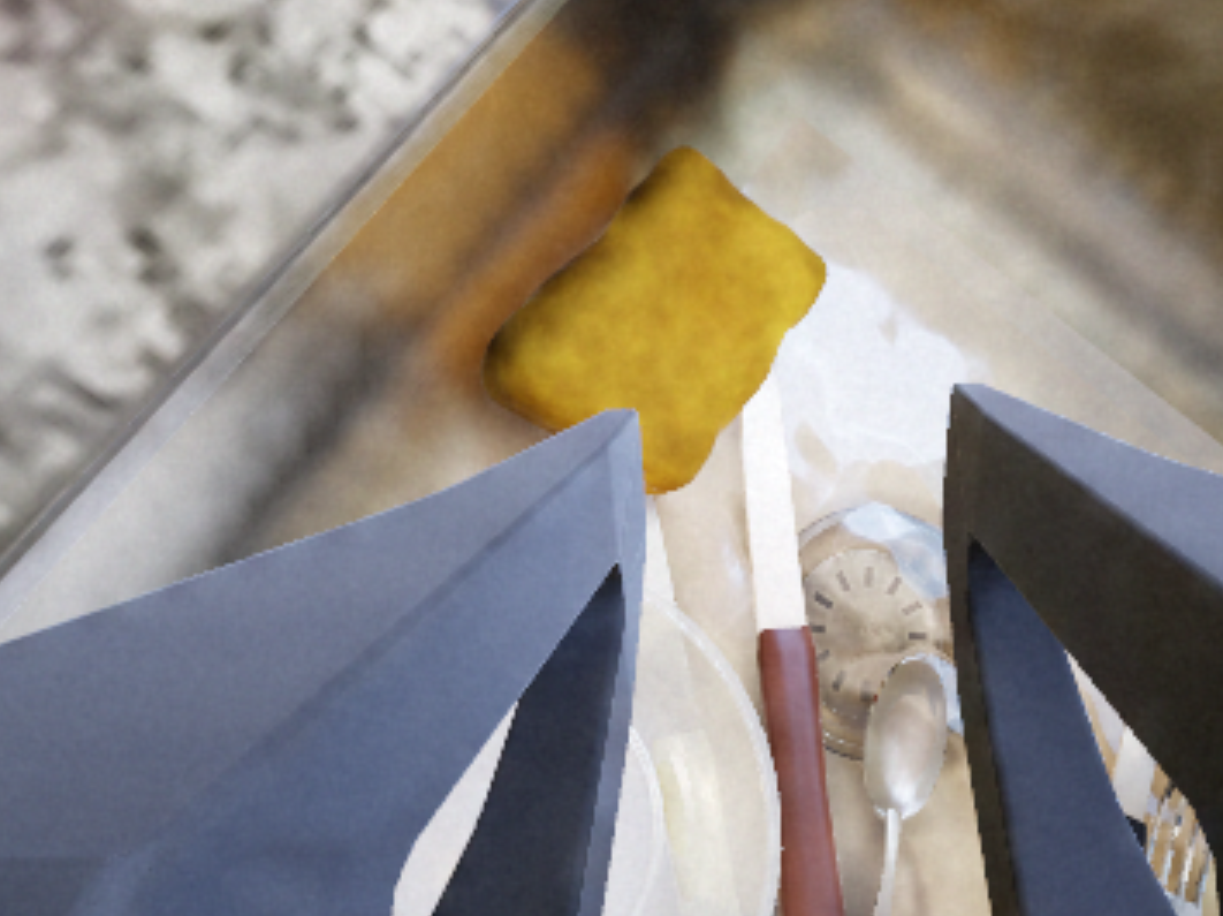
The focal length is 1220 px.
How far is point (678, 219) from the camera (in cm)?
31.8
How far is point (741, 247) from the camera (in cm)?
32.2
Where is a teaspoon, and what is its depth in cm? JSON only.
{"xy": [896, 814], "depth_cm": 32.7}
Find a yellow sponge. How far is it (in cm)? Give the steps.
Position in the image: (706, 343)
Edge pixels: (572, 259), (756, 391)
Size in pixels = √((756 - 572)² + (391 - 259)²) = 226 px
Physical size ≈ 5.8 cm
Depth = focal length × physical size / size in pixels = 1220 × 5.8 / 226 = 31.3 cm
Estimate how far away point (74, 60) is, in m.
0.168
